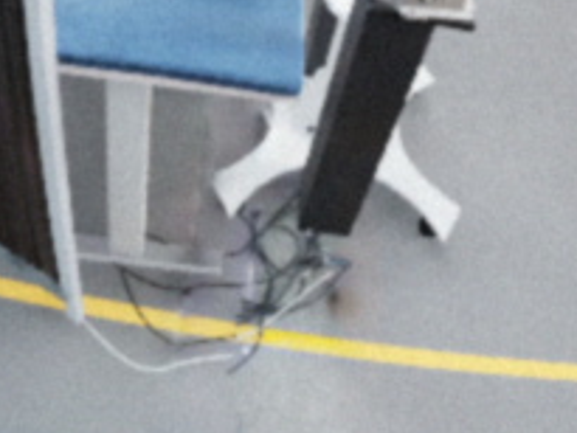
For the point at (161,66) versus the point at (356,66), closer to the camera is the point at (161,66).
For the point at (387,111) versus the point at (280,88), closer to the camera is the point at (280,88).
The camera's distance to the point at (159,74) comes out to 107.4 cm.
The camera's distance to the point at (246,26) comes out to 115.6 cm.
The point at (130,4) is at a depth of 114.1 cm.
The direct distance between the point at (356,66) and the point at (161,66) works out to 46.4 cm.
